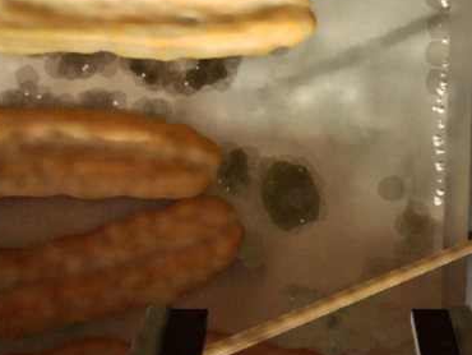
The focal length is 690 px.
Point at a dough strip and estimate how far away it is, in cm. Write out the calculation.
Position in the image: (35, 161)
Edge pixels: (61, 105), (61, 194)
Span in the image = 194 - 105 = 89 px
Physical span ~ 6.8 cm
Distance from the camera = focal length * physical span / span in the image = 690 * 6.8 / 89 = 52.7 cm
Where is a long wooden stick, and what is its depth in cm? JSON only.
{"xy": [332, 304], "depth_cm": 37.0}
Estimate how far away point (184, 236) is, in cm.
51.9
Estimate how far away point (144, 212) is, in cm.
53.3
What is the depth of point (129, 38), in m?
0.522
